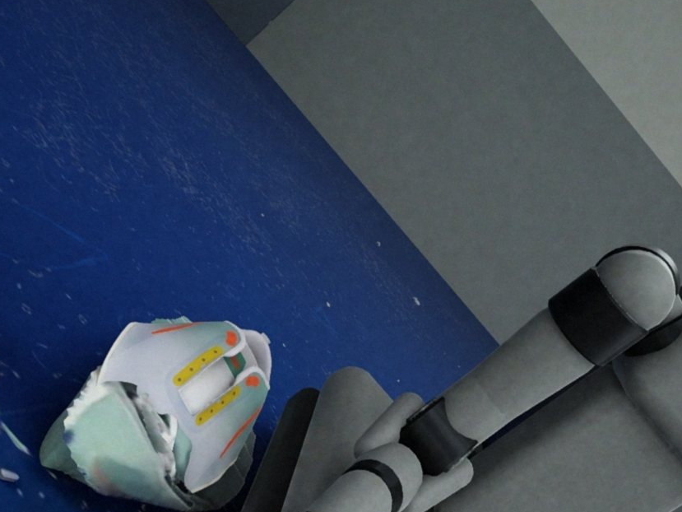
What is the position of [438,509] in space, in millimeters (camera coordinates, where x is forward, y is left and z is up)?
(1061, -119, -309)

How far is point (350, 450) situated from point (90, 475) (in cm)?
31.7

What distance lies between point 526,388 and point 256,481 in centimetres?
37.9

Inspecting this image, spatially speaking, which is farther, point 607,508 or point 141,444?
point 607,508

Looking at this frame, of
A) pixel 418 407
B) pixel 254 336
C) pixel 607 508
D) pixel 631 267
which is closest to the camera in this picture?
pixel 631 267

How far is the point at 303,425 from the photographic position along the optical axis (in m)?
1.22

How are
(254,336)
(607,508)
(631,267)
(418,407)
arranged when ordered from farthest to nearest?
(254,336)
(607,508)
(418,407)
(631,267)

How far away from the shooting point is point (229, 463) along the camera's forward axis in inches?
42.03

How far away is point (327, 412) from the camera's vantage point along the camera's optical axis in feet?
3.79

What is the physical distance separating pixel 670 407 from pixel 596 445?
3.81 inches

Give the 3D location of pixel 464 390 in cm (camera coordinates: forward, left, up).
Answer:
(93.6, -13.2, -14.4)

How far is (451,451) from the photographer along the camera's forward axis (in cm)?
91.6

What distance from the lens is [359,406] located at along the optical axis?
1.18 m

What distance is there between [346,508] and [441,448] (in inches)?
7.04

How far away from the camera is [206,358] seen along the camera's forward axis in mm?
1011

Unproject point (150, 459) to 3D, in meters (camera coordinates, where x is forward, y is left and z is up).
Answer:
(0.916, 0.202, -0.217)

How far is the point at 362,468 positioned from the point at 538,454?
271 mm

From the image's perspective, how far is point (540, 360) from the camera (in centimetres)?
90.3

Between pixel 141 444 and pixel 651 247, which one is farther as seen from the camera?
pixel 651 247

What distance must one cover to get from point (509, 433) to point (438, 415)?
0.666ft

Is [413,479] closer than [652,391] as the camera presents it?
Yes

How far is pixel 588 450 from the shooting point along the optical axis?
1.01m

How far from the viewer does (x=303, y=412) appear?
125.6cm
